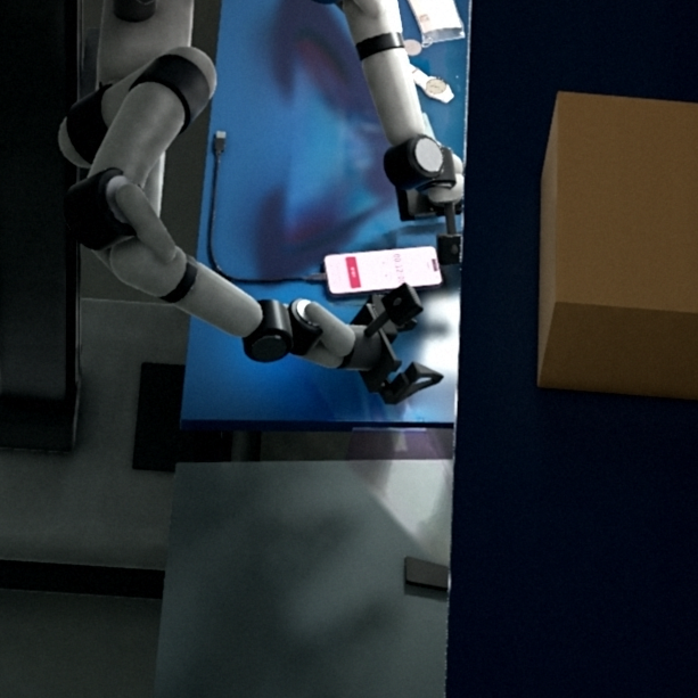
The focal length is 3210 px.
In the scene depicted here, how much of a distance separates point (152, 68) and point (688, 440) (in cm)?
90.9

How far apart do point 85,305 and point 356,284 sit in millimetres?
771

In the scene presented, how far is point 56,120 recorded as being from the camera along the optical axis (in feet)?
14.163

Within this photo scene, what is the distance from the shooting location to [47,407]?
485.6cm

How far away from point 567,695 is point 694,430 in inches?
14.78

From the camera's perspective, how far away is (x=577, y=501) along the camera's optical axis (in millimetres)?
3492

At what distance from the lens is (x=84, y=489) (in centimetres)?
487.5

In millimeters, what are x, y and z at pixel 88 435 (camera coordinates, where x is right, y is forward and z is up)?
(-400, 4933, -133)

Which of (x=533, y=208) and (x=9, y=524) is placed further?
(x=9, y=524)

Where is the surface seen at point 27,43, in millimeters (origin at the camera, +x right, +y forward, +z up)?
(-419, 4194, 398)

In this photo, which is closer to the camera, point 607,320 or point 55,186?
point 607,320

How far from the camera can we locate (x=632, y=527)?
136.90 inches

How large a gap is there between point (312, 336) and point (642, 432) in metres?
0.651

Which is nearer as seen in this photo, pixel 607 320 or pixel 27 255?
pixel 607 320

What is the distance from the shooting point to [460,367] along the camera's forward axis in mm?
3587

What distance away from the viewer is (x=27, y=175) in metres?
4.415

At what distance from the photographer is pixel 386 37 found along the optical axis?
423.0 centimetres
